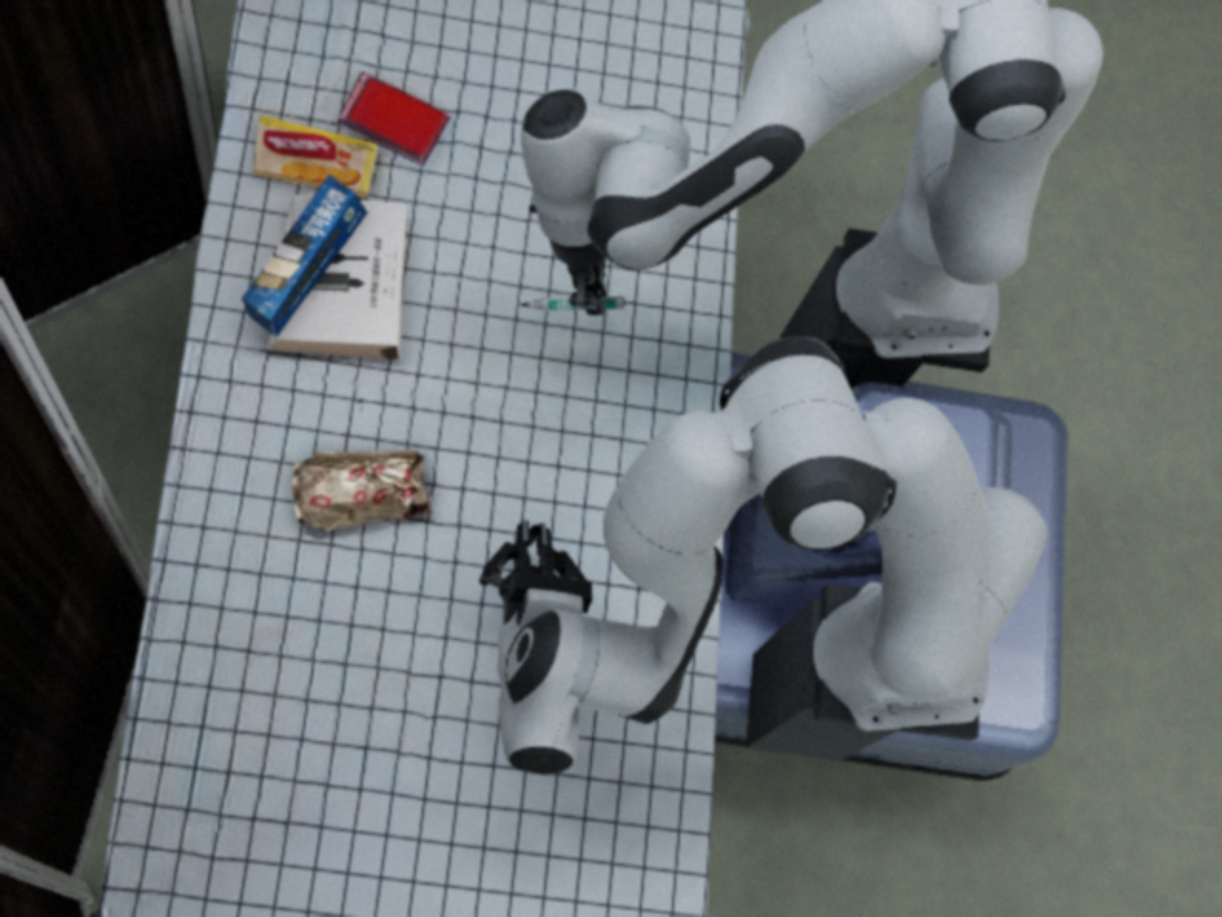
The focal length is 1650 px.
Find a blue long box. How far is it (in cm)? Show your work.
Location: (268, 302)
Edges: (256, 320), (351, 190)
Size in the image = sqrt((351 - 256)**2 + (320 - 190)**2) = 161 px
Actual size ~ 20.8 cm
Depth = focal length * actual size / size in the image = 1650 * 20.8 / 161 = 213.2 cm
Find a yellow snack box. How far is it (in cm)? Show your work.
Location: (272, 159)
Edges: (256, 144), (372, 170)
Size in the image = sqrt((372 - 256)**2 + (170 - 144)**2) = 119 px
Actual size ~ 15.4 cm
Depth = focal length * actual size / size in the image = 1650 * 15.4 / 119 = 213.5 cm
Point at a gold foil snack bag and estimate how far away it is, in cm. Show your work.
Location: (365, 497)
Edges: (293, 494), (423, 476)
Size in the image = sqrt((423 - 293)**2 + (494 - 476)**2) = 131 px
Actual size ~ 16.1 cm
Depth = focal length * actual size / size in the image = 1650 * 16.1 / 131 = 202.8 cm
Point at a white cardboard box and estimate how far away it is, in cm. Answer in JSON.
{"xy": [354, 293], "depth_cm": 209.0}
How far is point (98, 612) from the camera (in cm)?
223.3
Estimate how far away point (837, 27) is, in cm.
155.9
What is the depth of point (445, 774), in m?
1.965
